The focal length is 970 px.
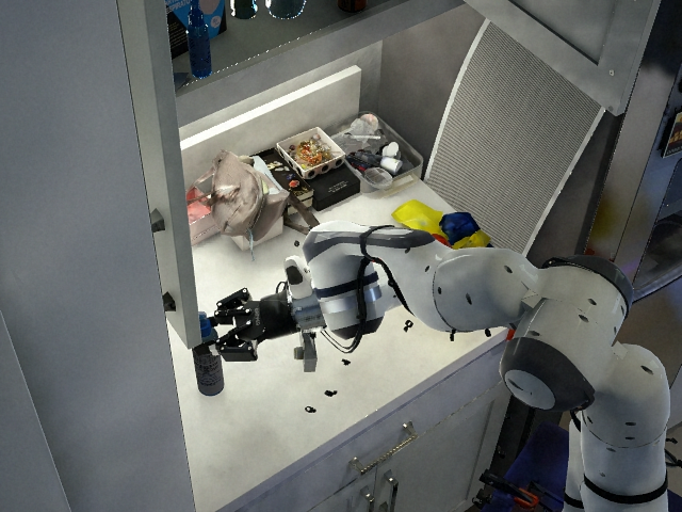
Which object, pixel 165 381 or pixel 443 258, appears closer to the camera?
pixel 165 381

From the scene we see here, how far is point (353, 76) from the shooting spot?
2.110m

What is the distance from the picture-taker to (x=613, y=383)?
118.5 centimetres

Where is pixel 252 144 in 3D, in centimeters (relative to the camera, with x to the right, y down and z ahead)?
(-18.7, -23.4, 204.2)

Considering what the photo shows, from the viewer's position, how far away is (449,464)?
2200mm

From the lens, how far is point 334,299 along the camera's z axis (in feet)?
4.804

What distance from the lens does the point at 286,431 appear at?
1.674m

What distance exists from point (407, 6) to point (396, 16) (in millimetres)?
25

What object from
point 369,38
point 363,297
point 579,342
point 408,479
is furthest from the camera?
point 408,479

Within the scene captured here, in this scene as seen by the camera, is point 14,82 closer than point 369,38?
Yes

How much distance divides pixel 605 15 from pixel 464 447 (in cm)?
111.4

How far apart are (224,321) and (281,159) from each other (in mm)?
538

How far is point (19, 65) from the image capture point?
2.360 feet

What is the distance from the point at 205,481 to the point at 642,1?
3.282ft

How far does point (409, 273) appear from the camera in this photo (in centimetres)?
130.7

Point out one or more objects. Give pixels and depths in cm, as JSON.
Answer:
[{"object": "white dotted tray", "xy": [334, 161], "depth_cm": 205.1}, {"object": "translucent container", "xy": [399, 185], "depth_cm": 207.0}, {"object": "yellow plastic bag", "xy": [425, 220], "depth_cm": 197.3}, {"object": "black box", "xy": [337, 187], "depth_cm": 203.7}, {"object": "taupe bag", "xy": [254, 216], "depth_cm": 185.2}]

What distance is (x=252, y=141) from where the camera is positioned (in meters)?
2.036

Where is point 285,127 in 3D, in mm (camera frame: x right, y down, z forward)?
(-120, -275, 2074)
